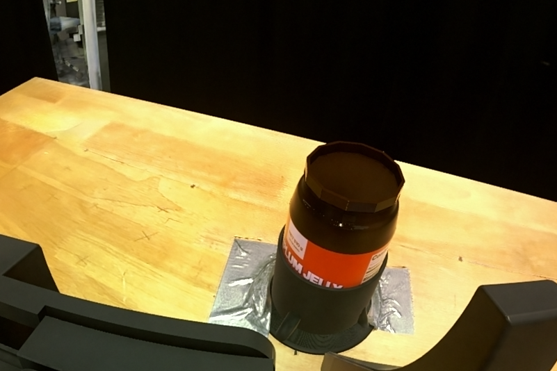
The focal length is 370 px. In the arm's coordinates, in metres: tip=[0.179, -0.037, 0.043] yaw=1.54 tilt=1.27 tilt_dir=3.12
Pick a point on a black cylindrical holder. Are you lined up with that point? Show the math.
Black cylindrical holder: at (277, 290)
Going straight down, the gripper lands: below the image
Gap right in the image ≈ 0.014 m
Gap up in the image ≈ 0.087 m
Image right, in the arm's axes = (cos(yaw), sin(yaw)) = (cos(1.54), sin(1.54)) = (0.031, 1.000)
Image up, in the arm's axes = (-sin(yaw), cos(yaw)) = (-1.000, 0.031)
Move = gap right × image right + gap up × image up = 0.014 × (0.031, 1.000) + 0.087 × (-1.000, 0.031) = (-0.087, 0.017) m
Goal = tip + move = (0.179, -0.037) + (-0.087, 0.017) = (0.092, -0.020) m
Distance to move = √((-0.087)² + 0.017²) = 0.089 m
Lined up (within 0.02 m)? 0.089 ≥ 0.02, so no
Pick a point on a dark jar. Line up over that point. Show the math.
Dark jar: at (329, 206)
Going straight down, the gripper lands: below the image
Gap right in the image ≈ 0.035 m
Gap up in the image ≈ 0.080 m
Image right, in the arm's axes = (cos(yaw), sin(yaw)) = (cos(1.54), sin(1.54)) = (0.031, 1.000)
Image up, in the arm's axes = (-sin(yaw), cos(yaw)) = (-1.000, 0.031)
Move = gap right × image right + gap up × image up = 0.035 × (0.031, 1.000) + 0.080 × (-1.000, 0.031) = (-0.079, 0.037) m
Goal = tip + move = (0.179, -0.037) + (-0.079, 0.037) = (0.100, 0.000) m
Distance to move = √((-0.079)² + 0.037²) = 0.087 m
Lined up before the move (within 0.02 m)? 0.087 ≥ 0.02, so no
